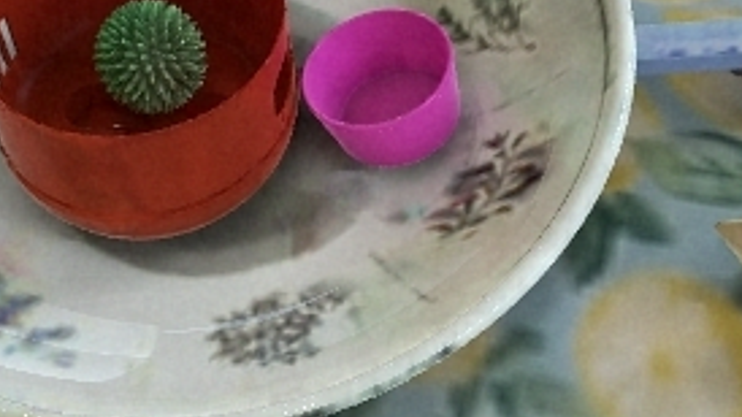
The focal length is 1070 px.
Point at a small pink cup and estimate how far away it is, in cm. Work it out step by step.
Pixel: (364, 96)
Edges: (338, 25), (441, 145)
Size in pixels = √((441 - 338)² + (145 - 25)²) = 158 px
True size ≈ 6.5 cm
Depth = focal length · true size / size in pixels = 1070 · 6.5 / 158 = 44.0 cm
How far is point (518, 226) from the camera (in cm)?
37.2
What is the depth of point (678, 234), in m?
0.423
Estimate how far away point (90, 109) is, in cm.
45.3
